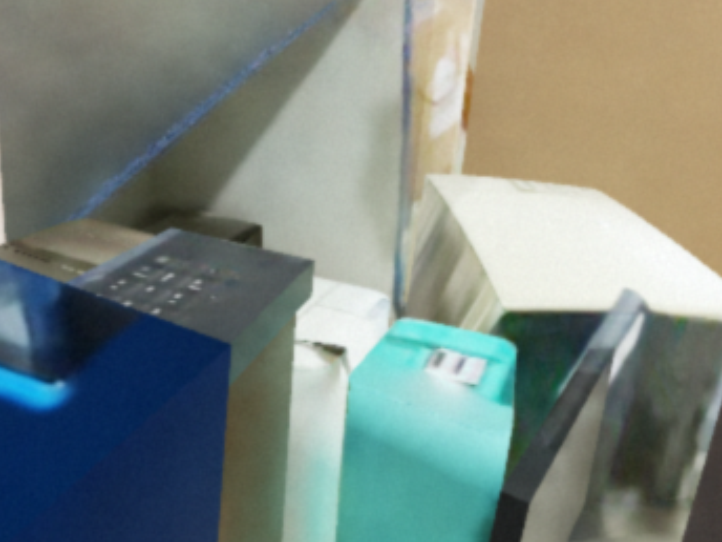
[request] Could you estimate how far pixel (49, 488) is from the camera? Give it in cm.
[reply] 22.7 centimetres.
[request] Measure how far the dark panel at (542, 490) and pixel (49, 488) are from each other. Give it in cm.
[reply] 35.6 centimetres.
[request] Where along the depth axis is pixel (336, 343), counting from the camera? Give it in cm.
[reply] 64.0 centimetres.
